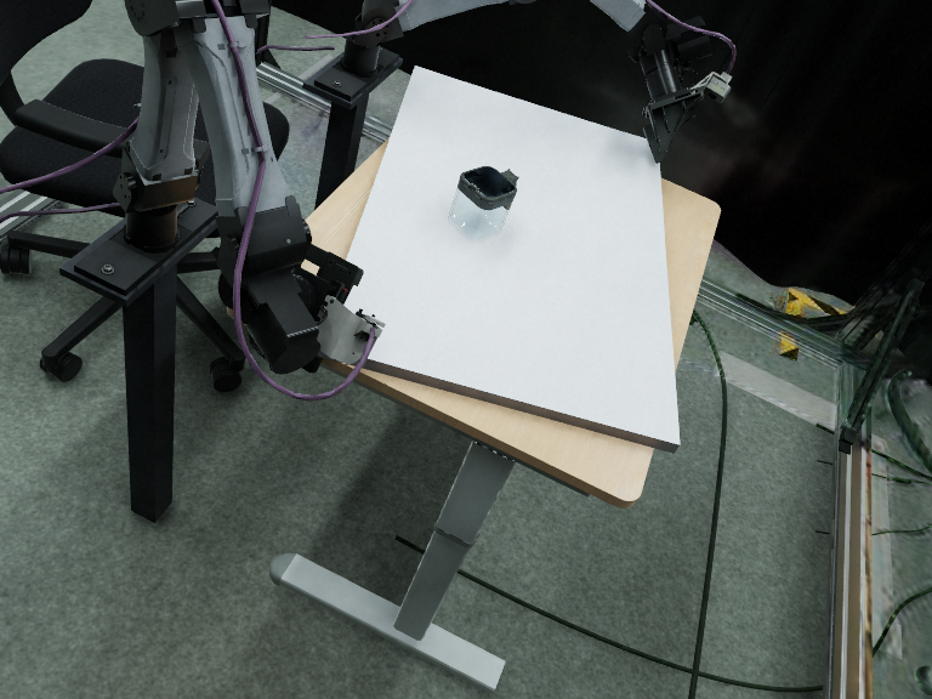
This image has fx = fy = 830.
Operator: How wide is the clear glass jar where the fingers would close on it?
Robot: 0.09 m
